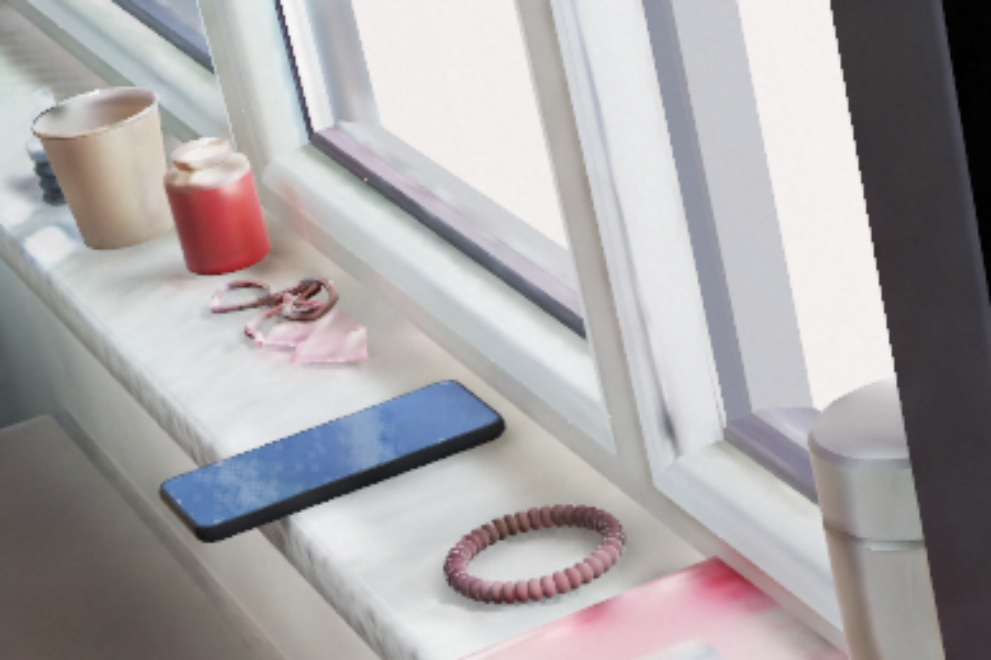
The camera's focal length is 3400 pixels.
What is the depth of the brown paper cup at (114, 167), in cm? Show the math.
True size ≈ 6.5 cm
Opposite edges: (53, 174), (165, 163)
Apparent size = sqrt((165 - 53)^2 + (174 - 163)^2) = 113 px
Depth = focal length * true size / apparent size = 3400 * 6.5 / 113 = 195.6 cm
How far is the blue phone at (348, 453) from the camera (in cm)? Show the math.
True size ≈ 16.3 cm
Opposite edges: (176, 516), (486, 403)
Apparent size = sqrt((486 - 176)^2 + (516 - 403)^2) = 330 px
Depth = focal length * true size / apparent size = 3400 * 16.3 / 330 = 167.9 cm
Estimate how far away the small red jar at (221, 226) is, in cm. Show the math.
True size ≈ 4.9 cm
Opposite edges: (178, 237), (262, 216)
Apparent size = sqrt((262 - 178)^2 + (237 - 216)^2) = 87 px
Depth = focal length * true size / apparent size = 3400 * 4.9 / 87 = 191.5 cm
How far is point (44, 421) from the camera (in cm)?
226.0
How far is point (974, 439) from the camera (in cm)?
85.2
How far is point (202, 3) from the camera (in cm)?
199.4
